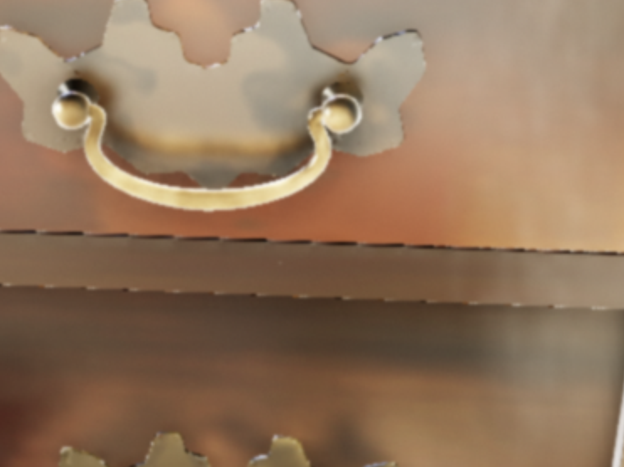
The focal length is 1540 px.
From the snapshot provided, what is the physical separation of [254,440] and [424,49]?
0.138 m

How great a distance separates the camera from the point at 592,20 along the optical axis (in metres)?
0.341

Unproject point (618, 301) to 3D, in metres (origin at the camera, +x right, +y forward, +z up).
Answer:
(0.077, 0.387, -0.017)

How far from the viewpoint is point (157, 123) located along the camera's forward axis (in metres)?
0.364

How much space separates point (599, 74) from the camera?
349mm

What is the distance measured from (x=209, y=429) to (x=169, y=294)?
0.049 metres

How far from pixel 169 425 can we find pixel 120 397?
0.017 metres

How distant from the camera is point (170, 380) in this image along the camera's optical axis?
0.422m

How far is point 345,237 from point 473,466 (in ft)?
0.298

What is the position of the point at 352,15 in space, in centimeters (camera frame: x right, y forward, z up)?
(0.9, 34.5, 4.9)

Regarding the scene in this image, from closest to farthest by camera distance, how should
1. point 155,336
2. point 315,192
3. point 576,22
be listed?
1. point 576,22
2. point 315,192
3. point 155,336

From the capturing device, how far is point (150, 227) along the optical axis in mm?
384

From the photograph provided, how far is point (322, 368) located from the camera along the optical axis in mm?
416

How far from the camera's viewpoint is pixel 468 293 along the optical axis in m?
0.388

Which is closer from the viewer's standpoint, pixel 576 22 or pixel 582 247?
pixel 576 22

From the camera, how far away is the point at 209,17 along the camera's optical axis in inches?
13.68

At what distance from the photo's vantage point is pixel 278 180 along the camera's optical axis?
1.180 ft

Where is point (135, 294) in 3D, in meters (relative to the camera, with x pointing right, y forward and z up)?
(-0.047, 0.405, -0.016)

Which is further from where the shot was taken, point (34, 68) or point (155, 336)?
point (155, 336)

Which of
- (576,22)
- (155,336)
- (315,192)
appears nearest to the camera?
(576,22)

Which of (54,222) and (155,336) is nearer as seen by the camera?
(54,222)

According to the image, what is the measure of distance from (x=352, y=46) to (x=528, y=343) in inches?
4.04

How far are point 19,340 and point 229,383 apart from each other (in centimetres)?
5.9
